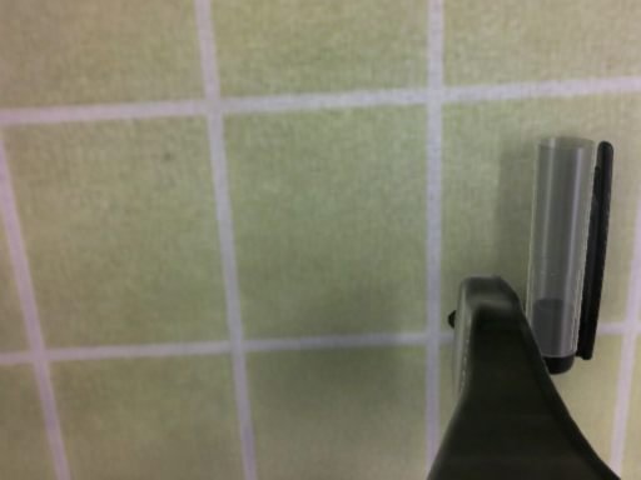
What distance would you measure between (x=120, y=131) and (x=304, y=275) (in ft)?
0.140

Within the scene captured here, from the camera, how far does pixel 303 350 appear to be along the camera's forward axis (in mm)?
141

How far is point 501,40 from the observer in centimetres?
12.1

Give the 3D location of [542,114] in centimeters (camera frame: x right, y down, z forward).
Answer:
(3.9, -2.2, 12.5)

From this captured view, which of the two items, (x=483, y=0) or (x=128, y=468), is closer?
(x=483, y=0)

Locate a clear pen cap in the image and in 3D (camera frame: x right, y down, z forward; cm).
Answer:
(550, 314), at (4.2, 1.3, 12.8)

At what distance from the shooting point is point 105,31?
0.120 meters

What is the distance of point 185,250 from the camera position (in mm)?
133

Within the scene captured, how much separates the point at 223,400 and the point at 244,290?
25 mm

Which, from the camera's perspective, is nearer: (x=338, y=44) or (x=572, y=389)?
(x=338, y=44)

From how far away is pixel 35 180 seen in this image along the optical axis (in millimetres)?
128

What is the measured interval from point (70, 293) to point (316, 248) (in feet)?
0.158

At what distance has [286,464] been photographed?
0.491 feet

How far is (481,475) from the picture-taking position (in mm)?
64

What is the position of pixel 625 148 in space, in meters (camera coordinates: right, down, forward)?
(0.055, -0.017, 0.128)

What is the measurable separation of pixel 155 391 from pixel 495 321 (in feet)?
0.254

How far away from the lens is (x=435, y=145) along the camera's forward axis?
12.7 centimetres
